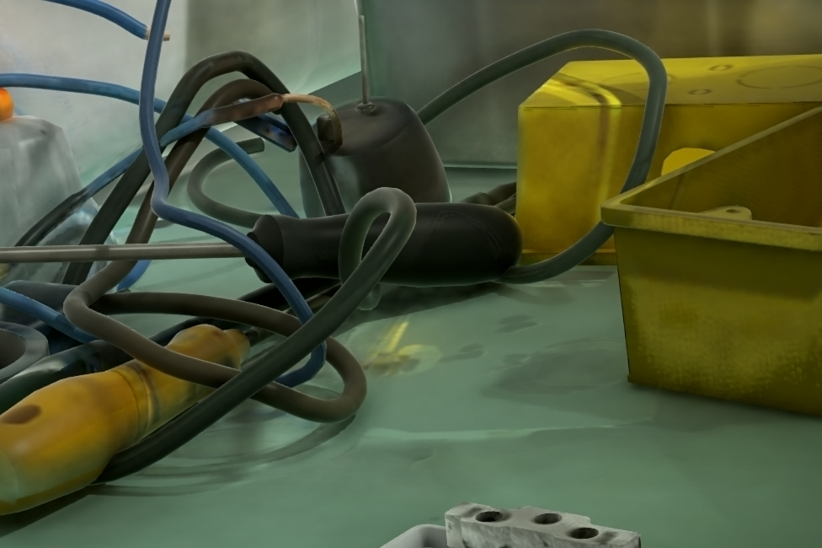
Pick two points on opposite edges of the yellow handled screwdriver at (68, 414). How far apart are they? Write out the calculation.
Physical span ~ 2.3 cm
Edges: (48, 385), (105, 466)
Apparent span = sqrt((105 - 48)**2 + (466 - 385)**2) = 99 px
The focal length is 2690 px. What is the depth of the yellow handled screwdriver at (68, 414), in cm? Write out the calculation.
Depth = focal length * physical span / apparent span = 2690 * 2.3 / 99 = 62.5 cm
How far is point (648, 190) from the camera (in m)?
0.66
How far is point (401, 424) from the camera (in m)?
0.65
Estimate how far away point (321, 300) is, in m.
0.72
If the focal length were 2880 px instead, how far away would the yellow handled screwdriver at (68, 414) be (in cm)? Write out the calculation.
Depth = focal length * physical span / apparent span = 2880 * 2.3 / 99 = 66.9 cm
